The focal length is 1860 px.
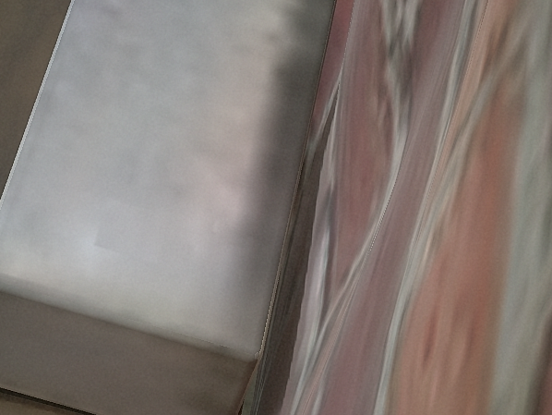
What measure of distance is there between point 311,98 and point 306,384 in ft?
0.348

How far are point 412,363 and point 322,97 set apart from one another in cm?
36.3

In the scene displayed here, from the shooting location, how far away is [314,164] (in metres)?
0.575

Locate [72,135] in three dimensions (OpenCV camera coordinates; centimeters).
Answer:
(-5.2, -1.8, 47.4)

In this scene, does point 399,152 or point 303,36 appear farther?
point 303,36

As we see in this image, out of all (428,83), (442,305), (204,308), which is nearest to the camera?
(442,305)

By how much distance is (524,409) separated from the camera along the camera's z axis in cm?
17.0

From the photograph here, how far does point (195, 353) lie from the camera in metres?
0.447

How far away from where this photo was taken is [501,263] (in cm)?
19.6

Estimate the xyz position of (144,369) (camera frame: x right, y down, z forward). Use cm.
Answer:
(-3.2, 3.9, 45.5)

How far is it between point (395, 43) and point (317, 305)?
73 millimetres

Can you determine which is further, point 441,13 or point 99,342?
point 99,342

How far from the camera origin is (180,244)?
460 millimetres

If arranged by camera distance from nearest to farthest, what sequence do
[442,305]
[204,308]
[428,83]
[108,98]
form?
1. [442,305]
2. [428,83]
3. [204,308]
4. [108,98]

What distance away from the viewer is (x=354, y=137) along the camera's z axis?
44.7 centimetres

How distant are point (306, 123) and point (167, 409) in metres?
0.087

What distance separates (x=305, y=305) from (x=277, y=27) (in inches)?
3.43

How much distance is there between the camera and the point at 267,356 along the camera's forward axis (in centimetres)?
54.1

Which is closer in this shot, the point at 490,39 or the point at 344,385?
the point at 490,39

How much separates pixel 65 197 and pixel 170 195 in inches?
1.06

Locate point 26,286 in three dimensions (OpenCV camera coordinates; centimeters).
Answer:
(-5.9, 1.9, 44.1)

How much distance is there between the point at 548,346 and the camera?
0.554 ft

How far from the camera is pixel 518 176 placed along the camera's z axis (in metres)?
0.200
